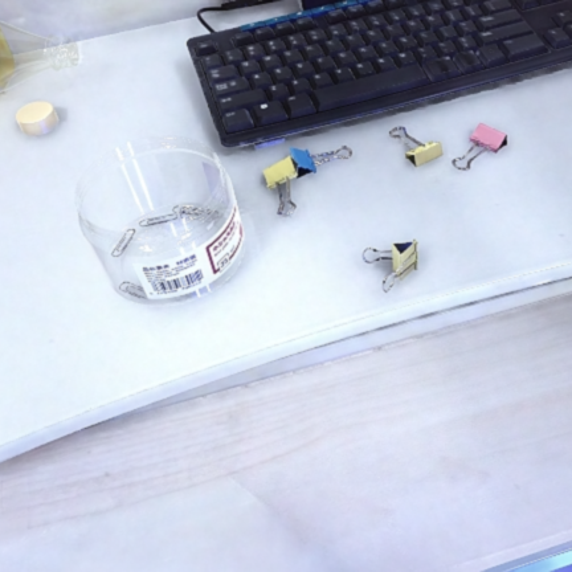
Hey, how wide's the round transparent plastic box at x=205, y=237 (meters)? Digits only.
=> 0.096
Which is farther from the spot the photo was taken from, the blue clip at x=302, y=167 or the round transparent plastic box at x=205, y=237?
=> blue clip
